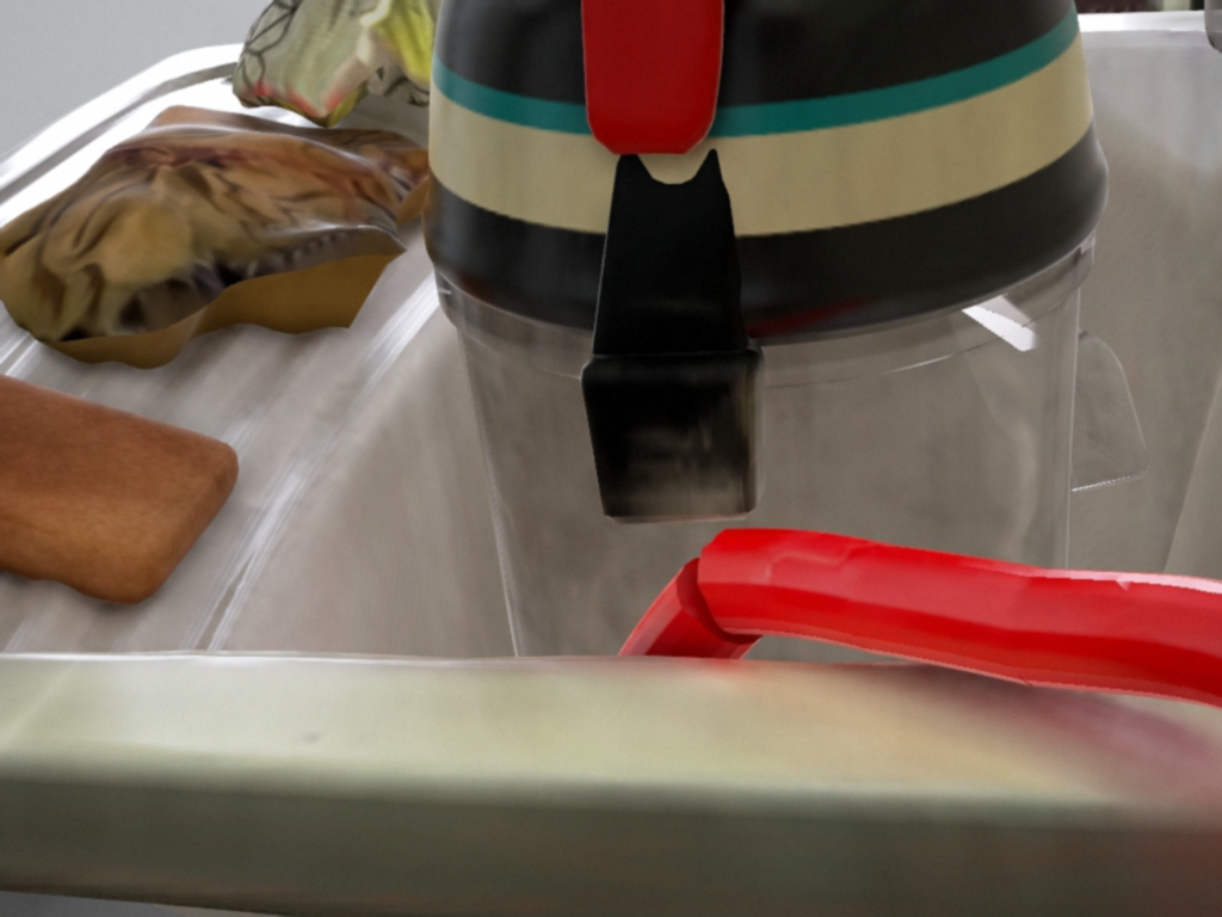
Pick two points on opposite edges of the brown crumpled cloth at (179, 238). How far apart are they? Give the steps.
Real span: about 12.3 cm
Endpoints: (9, 221), (394, 260)
Apparent span = sqrt((394 - 9)^2 + (260 - 221)^2) = 387 px
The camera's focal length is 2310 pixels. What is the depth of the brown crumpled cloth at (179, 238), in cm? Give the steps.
Depth = focal length * real span / apparent span = 2310 * 12.3 / 387 = 73.4 cm
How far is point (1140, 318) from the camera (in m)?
0.837
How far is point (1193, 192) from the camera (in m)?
0.816
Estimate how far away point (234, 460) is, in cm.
62.9
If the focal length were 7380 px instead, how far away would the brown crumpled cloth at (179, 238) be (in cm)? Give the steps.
Depth = focal length * real span / apparent span = 7380 * 12.3 / 387 = 234.6 cm
